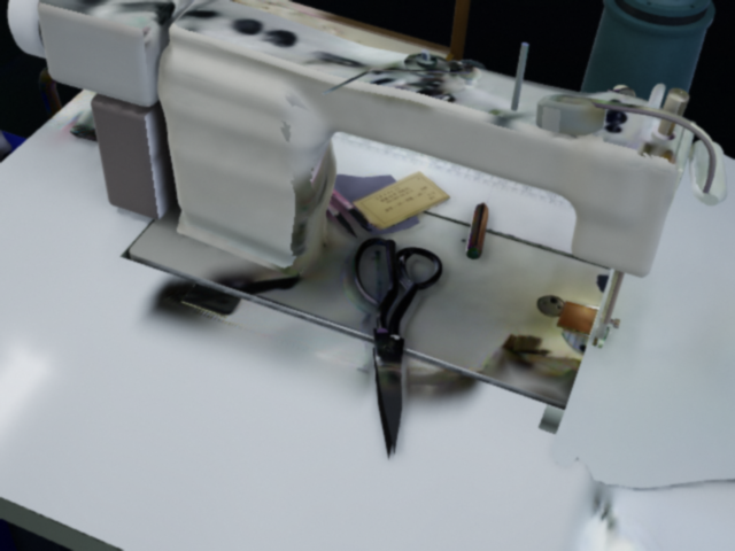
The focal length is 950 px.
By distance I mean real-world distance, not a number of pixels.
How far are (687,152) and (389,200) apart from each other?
1.106ft

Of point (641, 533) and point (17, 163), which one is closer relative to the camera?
point (641, 533)

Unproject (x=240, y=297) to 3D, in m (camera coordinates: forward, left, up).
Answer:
(0.860, 0.115, -0.020)

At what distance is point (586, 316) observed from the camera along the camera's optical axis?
0.85 metres

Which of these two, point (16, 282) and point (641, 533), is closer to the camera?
point (641, 533)

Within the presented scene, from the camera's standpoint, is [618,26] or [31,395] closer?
[31,395]

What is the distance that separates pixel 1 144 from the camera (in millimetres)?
1089

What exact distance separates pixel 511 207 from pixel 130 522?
0.48 meters

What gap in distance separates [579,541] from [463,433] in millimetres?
121

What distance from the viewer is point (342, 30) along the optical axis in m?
1.61

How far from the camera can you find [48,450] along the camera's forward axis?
2.387 feet

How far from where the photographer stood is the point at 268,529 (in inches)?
27.07

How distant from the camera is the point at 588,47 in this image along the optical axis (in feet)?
8.44

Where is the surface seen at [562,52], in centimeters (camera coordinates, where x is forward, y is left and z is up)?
(254.9, -52.2, 59.9)

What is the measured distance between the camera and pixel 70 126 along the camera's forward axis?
1016 mm

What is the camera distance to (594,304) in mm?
862

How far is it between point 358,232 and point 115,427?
0.990 feet
